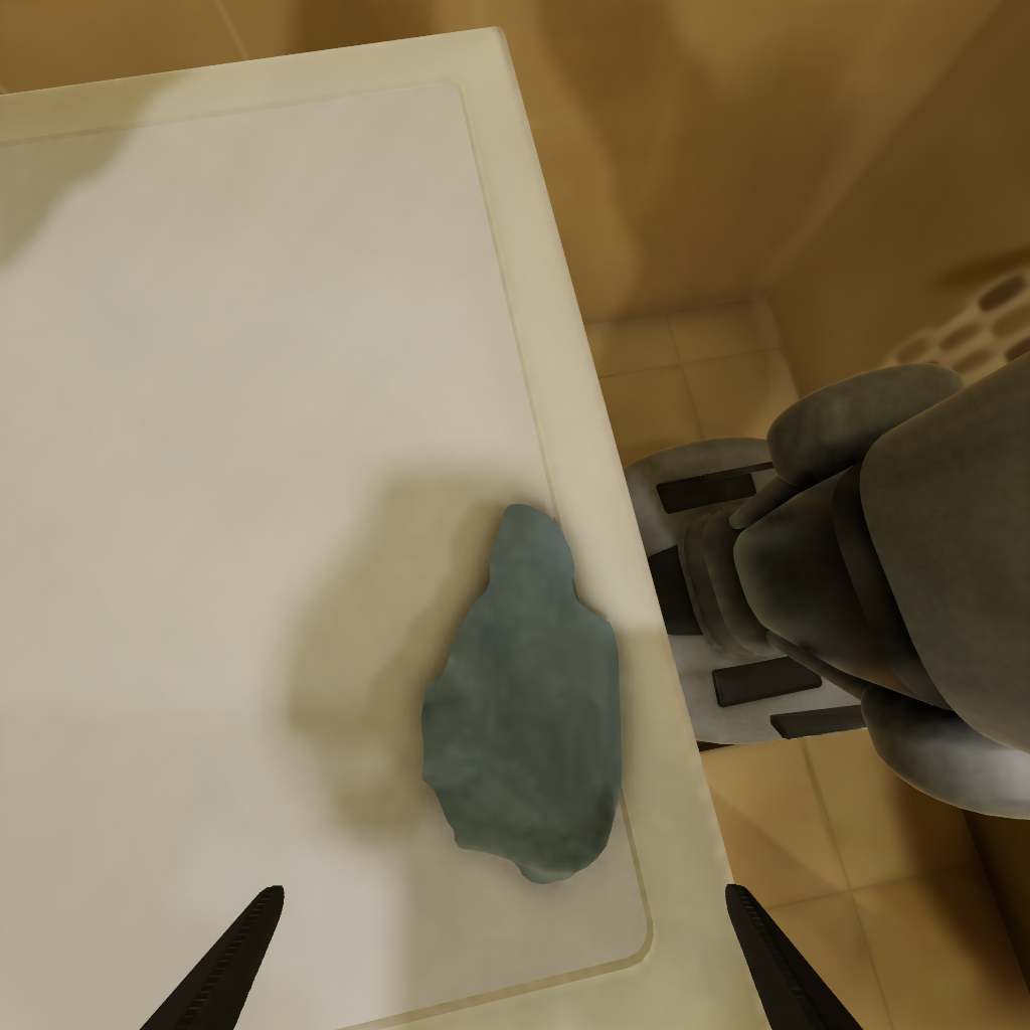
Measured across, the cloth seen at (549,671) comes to 6.5 cm.
